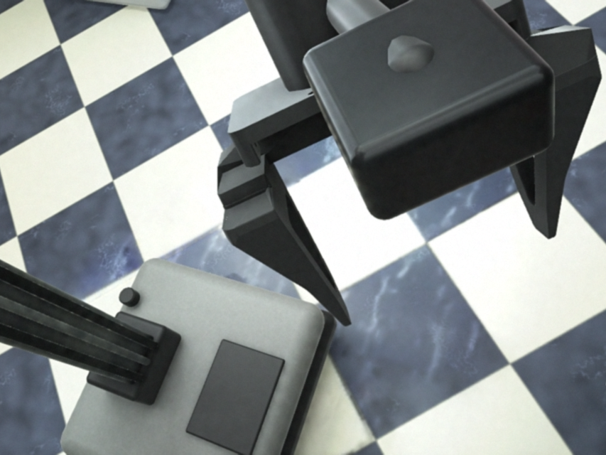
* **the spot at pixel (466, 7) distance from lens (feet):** 0.4
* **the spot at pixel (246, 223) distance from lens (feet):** 0.6
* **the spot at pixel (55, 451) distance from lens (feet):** 4.6
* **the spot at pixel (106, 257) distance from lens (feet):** 5.2
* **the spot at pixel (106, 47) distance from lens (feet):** 6.4
